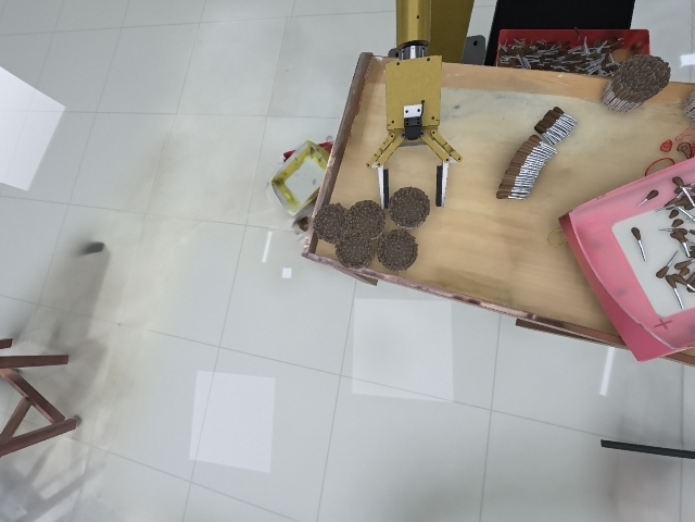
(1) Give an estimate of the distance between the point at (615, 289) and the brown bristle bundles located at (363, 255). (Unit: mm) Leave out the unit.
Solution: 380
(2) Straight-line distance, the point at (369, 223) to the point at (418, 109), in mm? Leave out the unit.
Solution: 195
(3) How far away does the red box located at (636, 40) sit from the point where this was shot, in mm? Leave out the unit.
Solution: 682
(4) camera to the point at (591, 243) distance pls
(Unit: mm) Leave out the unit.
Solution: 436
